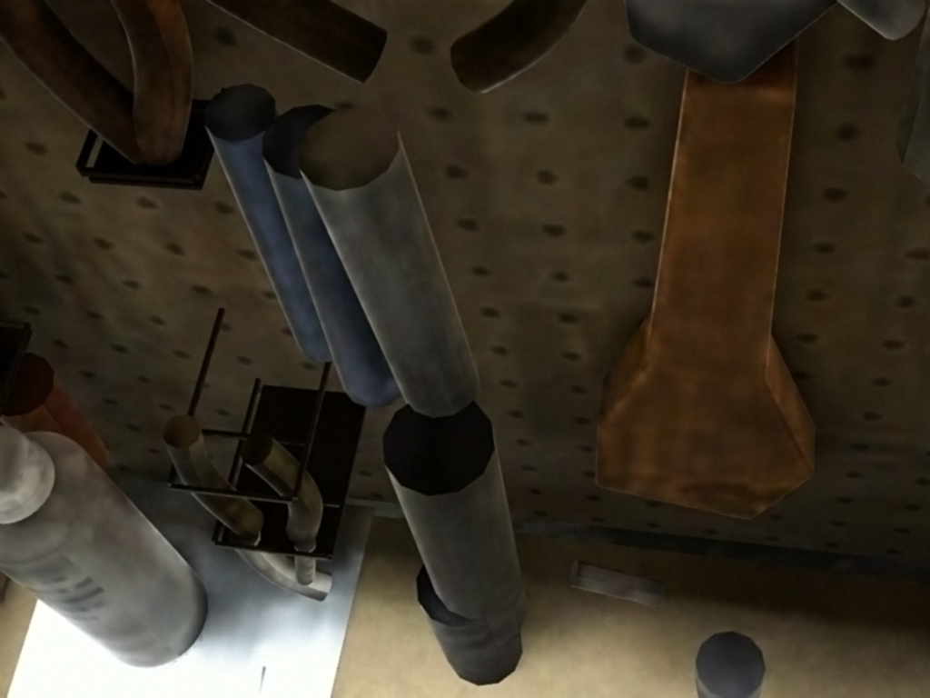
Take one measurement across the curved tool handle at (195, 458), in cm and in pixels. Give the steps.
Actual size ≈ 1.2 cm
Edge pixels: (176, 469), (206, 452)
Size in pixels = √((206 - 176)² + (469 - 452)²) = 34 px
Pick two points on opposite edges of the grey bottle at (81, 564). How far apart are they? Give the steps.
Actual size ≈ 4.9 cm
Edge pixels: (44, 603), (138, 508)
Size in pixels = √((138 - 44)² + (603 - 508)²) = 134 px
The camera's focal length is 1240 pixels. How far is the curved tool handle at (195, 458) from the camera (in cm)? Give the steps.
Depth = focal length · actual size / size in pixels = 1240 · 1.2 / 34 = 43.8 cm
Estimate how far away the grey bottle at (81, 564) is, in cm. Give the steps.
Depth = focal length · actual size / size in pixels = 1240 · 4.9 / 134 = 45.3 cm
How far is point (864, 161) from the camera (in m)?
0.312
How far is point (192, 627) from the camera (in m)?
0.547
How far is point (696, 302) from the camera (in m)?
0.334
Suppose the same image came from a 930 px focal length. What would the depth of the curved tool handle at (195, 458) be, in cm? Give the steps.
Depth = focal length · actual size / size in pixels = 930 · 1.2 / 34 = 32.8 cm
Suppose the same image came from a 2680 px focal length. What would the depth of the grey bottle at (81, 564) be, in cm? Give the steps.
Depth = focal length · actual size / size in pixels = 2680 · 4.9 / 134 = 98.0 cm
